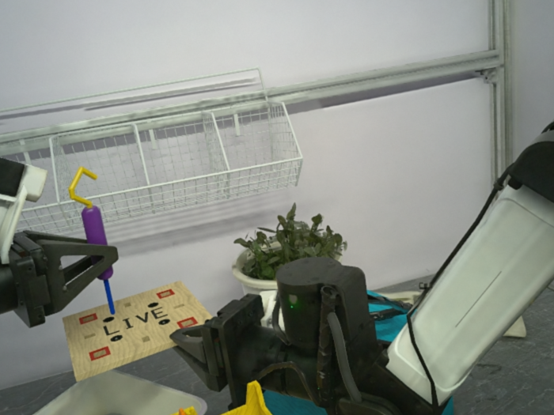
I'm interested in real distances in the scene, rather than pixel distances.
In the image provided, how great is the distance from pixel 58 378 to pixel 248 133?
501 mm

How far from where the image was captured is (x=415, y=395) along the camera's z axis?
37.9 centimetres

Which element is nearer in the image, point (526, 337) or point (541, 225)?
point (541, 225)

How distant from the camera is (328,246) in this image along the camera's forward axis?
71.9 centimetres

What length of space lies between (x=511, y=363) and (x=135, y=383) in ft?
1.669

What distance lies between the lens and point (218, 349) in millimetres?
486

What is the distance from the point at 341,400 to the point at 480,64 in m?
0.742

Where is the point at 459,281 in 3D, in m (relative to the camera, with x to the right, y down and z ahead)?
(0.119, 0.048, 0.343)

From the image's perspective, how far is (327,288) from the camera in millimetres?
407

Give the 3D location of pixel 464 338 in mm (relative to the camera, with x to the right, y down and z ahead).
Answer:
(126, 89, 354)

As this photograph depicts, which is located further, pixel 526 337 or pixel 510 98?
pixel 510 98

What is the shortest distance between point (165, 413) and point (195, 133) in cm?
41.6

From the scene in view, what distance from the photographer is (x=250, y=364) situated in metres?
0.479

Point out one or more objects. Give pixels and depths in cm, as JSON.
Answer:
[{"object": "long white wire basket", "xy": [58, 134], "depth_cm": 77.8}, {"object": "green plant", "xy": [257, 262], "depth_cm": 74.8}, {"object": "wooden board", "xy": [162, 315], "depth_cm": 61.4}]

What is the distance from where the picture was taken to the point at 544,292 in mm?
887

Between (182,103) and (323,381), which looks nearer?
(323,381)

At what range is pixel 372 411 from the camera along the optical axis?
1.272 ft

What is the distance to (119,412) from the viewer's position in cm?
72.4
